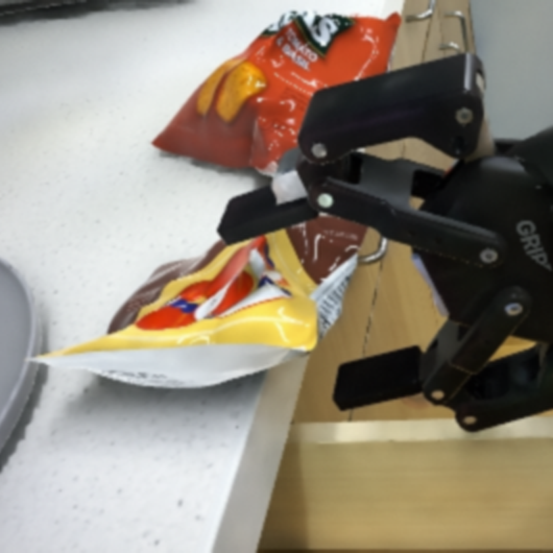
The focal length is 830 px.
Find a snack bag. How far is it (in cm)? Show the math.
Pixel: (210, 306)
Opposite edges: (52, 365), (354, 267)
Apparent size = sqrt((354 - 52)^2 + (365 - 267)^2) = 318 px
Real size: about 13.1 cm
Distance from the camera = focal length * real size / apparent size = 830 * 13.1 / 318 = 34.2 cm
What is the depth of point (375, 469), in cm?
40.6
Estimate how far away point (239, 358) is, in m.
0.300
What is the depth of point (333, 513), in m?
0.434
